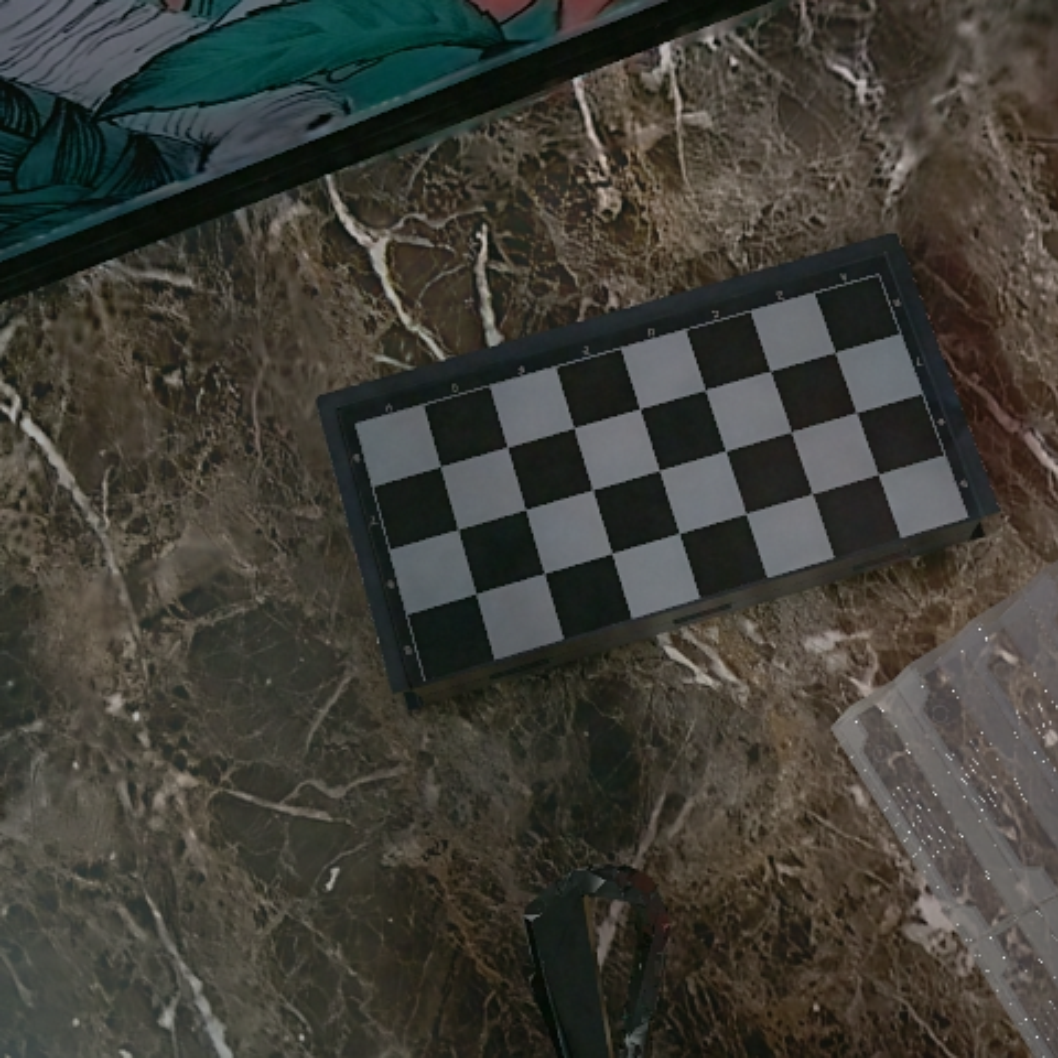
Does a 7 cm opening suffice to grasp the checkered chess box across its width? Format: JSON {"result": false}
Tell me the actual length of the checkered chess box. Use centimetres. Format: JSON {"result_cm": 24.6}
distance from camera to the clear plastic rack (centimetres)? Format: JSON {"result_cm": 61.4}
